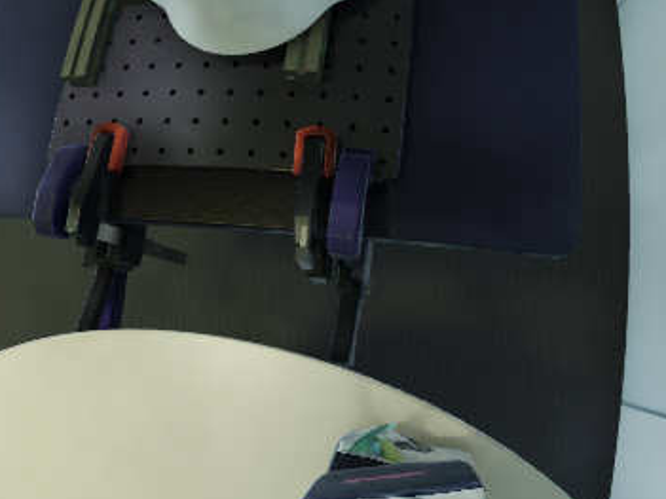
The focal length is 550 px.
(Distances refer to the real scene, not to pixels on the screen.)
* **distance from point column 103, row 264 to point column 577, row 46:** 47.0 cm.
* **depth at point column 213, row 418:** 36.7 cm.
* **Distance (point column 477, row 179, point column 213, row 418):** 26.5 cm.
